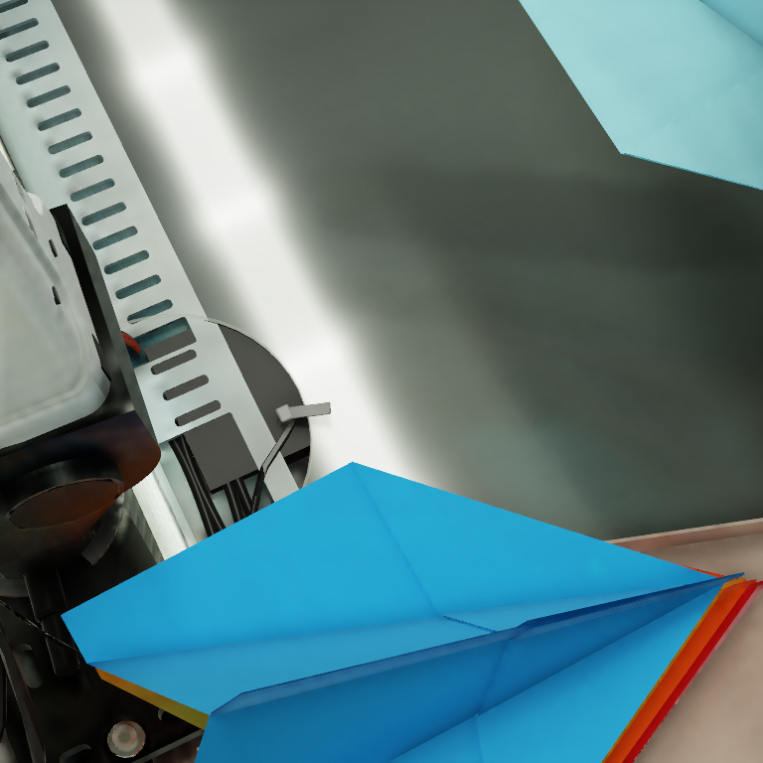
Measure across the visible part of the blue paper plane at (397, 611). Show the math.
Real span ~ 20.1 cm
Edge pixels: (65, 611), (704, 611)
Span in the image = 704 - 65 = 639 px
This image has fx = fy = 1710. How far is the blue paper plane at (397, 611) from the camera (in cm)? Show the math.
Depth = focal length * real span / span in the image = 1710 * 20.1 / 639 = 53.8 cm
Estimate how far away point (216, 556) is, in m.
0.51
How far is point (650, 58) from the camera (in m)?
0.47
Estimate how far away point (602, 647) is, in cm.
54.0
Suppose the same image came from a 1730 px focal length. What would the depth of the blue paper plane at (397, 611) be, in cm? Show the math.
Depth = focal length * real span / span in the image = 1730 * 20.1 / 639 = 54.4 cm
